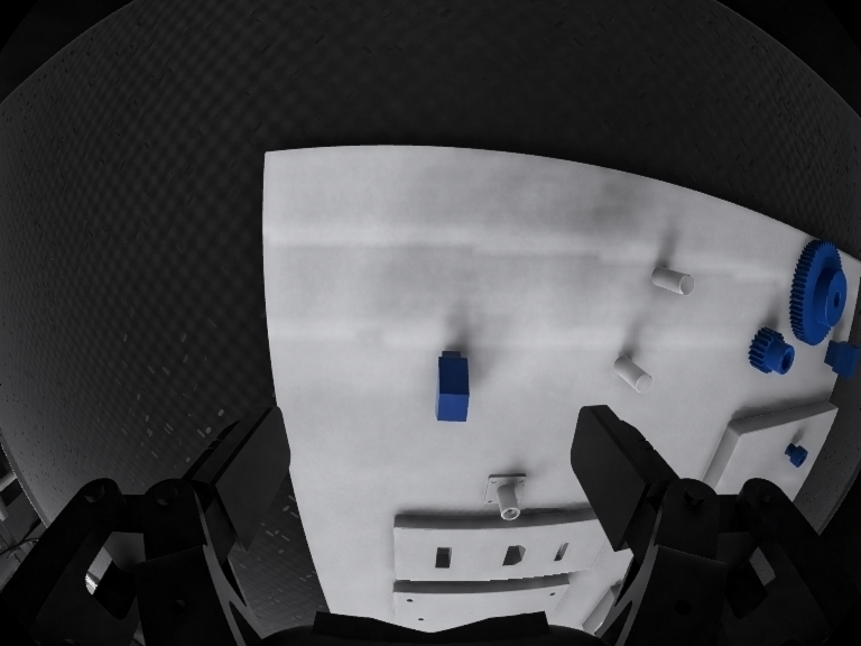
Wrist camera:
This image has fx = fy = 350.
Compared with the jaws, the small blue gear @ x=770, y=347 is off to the right.
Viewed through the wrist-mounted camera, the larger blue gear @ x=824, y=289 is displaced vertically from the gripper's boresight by 46 mm up.
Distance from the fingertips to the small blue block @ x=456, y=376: 19 mm.
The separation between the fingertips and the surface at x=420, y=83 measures 118 mm.
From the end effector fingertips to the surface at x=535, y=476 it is 77 mm.
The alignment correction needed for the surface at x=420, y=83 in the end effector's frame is 4 mm left and 111 mm up.
